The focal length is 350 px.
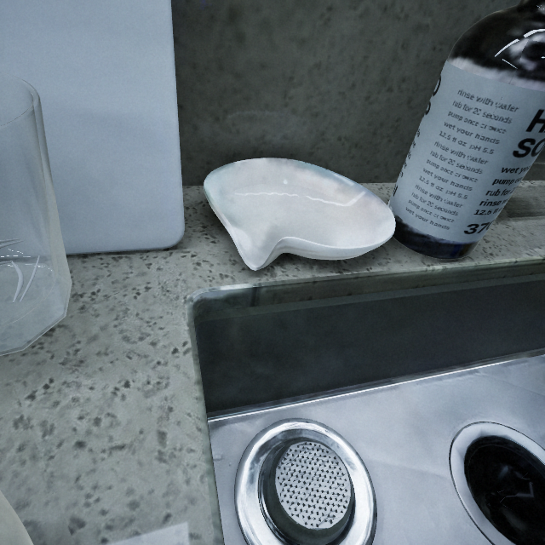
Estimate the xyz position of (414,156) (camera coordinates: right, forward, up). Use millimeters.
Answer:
(98, 239, 80)

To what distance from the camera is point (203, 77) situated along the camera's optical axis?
23.7cm

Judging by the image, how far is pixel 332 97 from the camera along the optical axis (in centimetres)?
27.1

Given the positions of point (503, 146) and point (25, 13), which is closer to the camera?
point (25, 13)

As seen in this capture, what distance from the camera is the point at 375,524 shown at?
10.33 inches

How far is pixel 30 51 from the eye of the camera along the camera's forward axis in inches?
6.15

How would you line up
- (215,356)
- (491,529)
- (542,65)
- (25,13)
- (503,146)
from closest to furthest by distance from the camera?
(25,13) → (542,65) → (503,146) → (215,356) → (491,529)

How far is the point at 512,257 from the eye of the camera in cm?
27.5

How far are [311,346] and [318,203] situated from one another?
0.11 metres

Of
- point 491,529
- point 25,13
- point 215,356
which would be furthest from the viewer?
point 491,529

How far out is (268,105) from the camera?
26.2cm

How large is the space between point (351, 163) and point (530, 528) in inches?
14.04

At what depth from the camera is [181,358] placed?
17.0 centimetres

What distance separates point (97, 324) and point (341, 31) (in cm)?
24.5

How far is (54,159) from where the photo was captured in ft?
0.59

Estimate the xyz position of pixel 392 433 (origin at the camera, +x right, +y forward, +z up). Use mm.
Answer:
(110, 320, -148)

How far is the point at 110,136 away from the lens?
0.599 ft

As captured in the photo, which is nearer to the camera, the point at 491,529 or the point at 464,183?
the point at 464,183

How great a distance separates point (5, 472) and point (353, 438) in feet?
0.86

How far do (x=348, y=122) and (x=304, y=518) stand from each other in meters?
0.30

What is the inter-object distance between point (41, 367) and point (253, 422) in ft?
0.63

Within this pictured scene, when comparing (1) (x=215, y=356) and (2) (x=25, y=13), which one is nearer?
(2) (x=25, y=13)

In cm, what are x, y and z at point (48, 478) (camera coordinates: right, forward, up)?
(-8.2, 12.7, -7.5)
